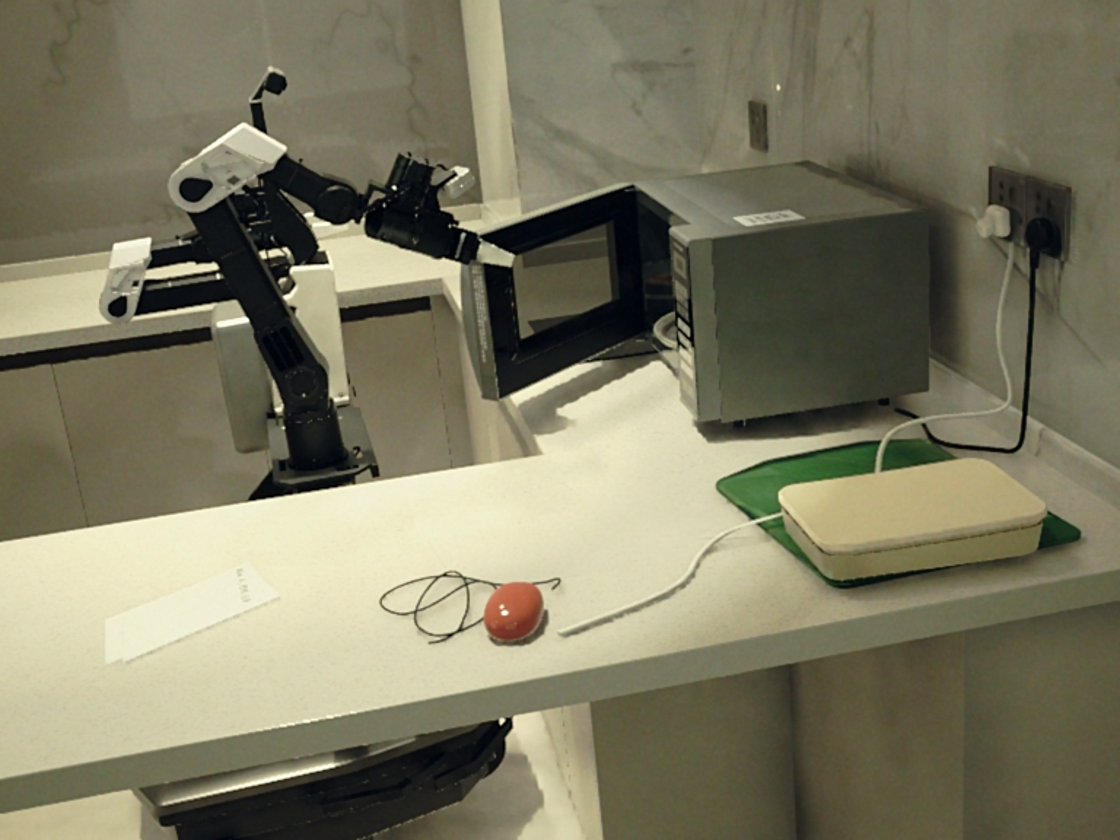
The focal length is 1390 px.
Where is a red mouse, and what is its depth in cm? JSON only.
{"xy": [524, 601], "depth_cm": 145.7}
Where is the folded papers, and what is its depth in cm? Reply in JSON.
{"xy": [228, 591], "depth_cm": 161.2}
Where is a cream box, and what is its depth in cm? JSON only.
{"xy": [834, 524], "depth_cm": 150.5}
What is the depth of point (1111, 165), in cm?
153.4
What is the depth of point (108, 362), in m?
2.98
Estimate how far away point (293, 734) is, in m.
1.33
